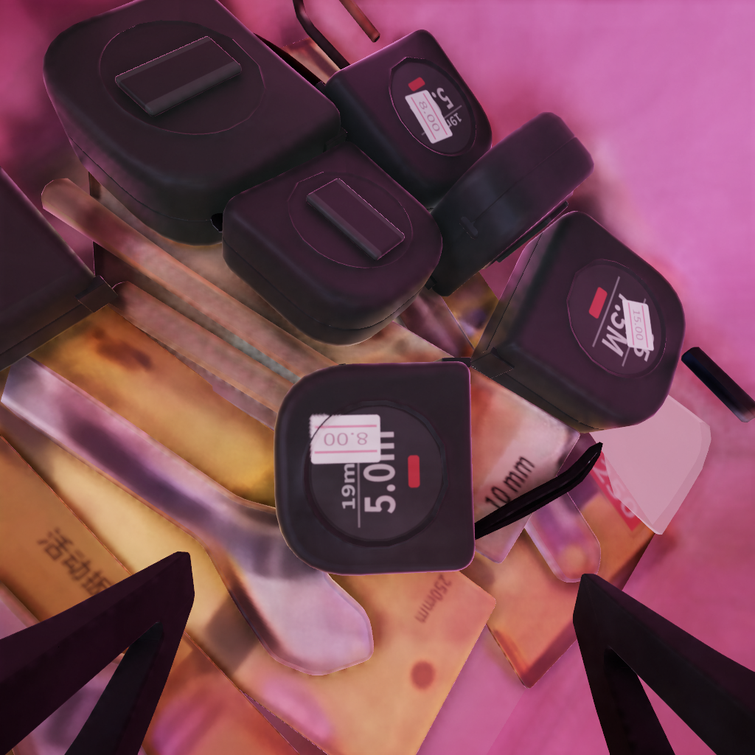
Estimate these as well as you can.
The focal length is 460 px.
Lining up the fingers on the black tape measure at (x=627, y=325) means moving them 10 cm right and 4 cm up.
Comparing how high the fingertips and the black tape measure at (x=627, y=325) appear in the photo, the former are lower.
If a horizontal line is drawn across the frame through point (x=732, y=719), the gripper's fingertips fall above it.
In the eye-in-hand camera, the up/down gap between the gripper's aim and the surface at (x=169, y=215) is 8 cm up.
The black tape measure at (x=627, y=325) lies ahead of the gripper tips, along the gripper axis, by 12 cm.
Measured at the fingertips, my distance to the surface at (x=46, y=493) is 13 cm.
